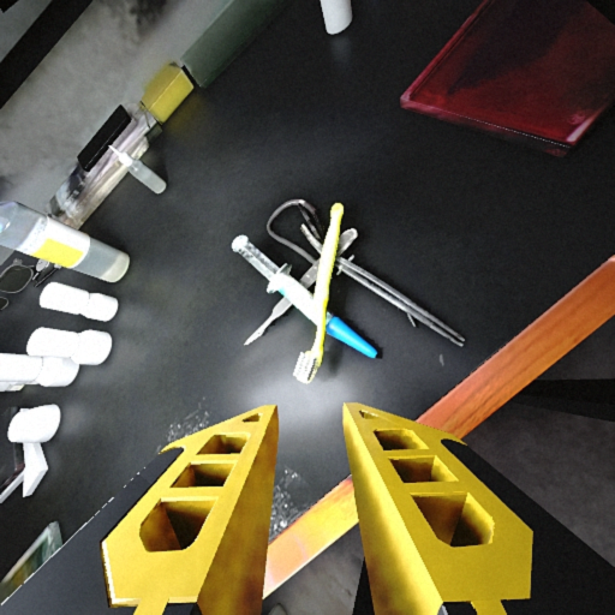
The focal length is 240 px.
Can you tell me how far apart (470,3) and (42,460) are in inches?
26.61

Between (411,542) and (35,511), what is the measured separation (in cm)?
42.6

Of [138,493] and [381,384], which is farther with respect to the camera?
[381,384]

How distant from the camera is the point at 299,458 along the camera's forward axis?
7.02 inches

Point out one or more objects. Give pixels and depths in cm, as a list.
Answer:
- yellow toothbrush (311, 362): 16.1 cm
- steel scalpel (285, 306): 21.2 cm
- small white jar (39, 424): 27.0 cm
- syringe (293, 286): 19.6 cm
- large clear bottle (48, 238): 24.9 cm
- black rectangular block (121, 124): 40.1 cm

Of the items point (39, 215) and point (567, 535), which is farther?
point (39, 215)

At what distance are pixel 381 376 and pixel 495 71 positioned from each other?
0.27 meters

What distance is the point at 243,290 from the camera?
243mm

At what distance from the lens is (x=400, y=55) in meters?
0.26

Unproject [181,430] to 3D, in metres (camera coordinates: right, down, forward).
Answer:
(-0.117, 0.115, 0.222)

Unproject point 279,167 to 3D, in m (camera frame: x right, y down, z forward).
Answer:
(-0.033, -0.161, 0.274)

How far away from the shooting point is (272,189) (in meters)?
0.27

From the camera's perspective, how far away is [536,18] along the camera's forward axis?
0.20 meters

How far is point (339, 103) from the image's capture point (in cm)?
26.8

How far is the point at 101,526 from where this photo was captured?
0.04 m

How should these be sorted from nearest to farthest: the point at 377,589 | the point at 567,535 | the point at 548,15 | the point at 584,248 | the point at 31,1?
the point at 567,535 → the point at 377,589 → the point at 584,248 → the point at 548,15 → the point at 31,1

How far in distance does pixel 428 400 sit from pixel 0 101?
760mm

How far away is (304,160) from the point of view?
0.863ft
